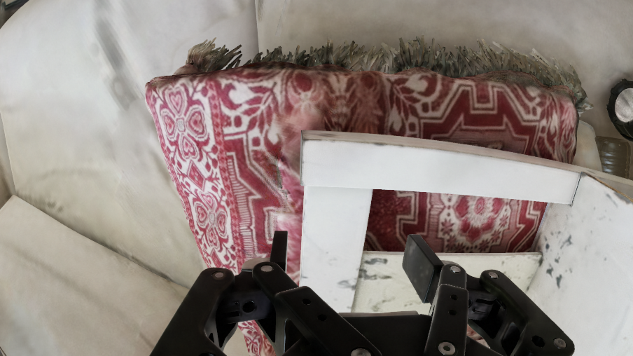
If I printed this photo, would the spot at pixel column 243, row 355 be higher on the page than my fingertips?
No.
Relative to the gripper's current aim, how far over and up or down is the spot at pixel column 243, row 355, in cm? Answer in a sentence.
10.9 cm left and 30.0 cm down should do it.
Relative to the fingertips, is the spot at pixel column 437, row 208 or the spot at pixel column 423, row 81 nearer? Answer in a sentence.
The spot at pixel column 437, row 208 is the nearer one.
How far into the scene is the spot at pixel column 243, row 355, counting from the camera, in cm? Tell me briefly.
Roughly 45.5 cm.
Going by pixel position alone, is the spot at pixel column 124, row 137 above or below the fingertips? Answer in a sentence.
The spot at pixel column 124, row 137 appears above the fingertips in the shot.
